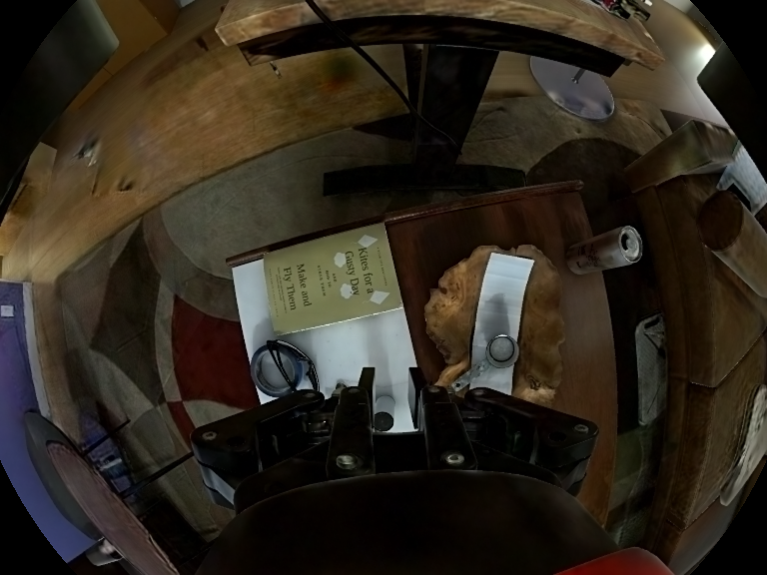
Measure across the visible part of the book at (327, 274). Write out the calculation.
True span ≈ 13.8 cm
Edge pixels: (319, 237), (339, 322)
Span in the image = √((339 − 319)² + (322 − 237)²) = 87 px
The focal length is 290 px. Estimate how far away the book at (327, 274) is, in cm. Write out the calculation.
Depth = focal length × true span ÷ span in the image = 290 × 13.8 ÷ 87 = 46.0 cm
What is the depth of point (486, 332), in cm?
44.6
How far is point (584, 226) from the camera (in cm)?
45.9
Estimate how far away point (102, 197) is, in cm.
101.6
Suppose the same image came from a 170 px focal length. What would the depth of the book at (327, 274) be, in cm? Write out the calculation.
Depth = focal length × true span ÷ span in the image = 170 × 13.8 ÷ 87 = 27.0 cm
